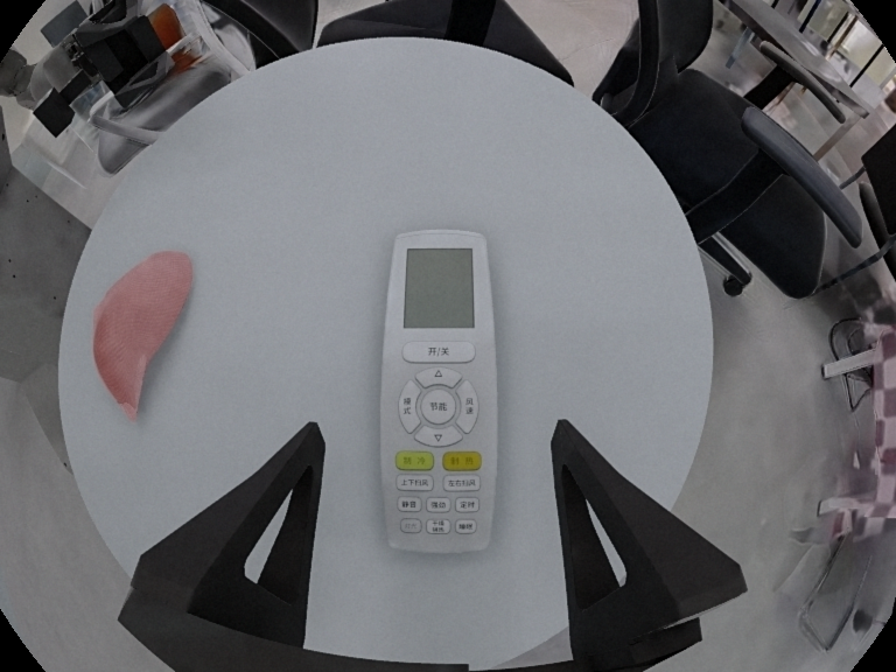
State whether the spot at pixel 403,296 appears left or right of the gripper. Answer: left
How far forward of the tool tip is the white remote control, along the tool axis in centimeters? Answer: 2.9
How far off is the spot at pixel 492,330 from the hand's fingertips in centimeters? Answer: 6.2
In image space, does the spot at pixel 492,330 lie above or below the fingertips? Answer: above
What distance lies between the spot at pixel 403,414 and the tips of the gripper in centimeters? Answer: 3.5
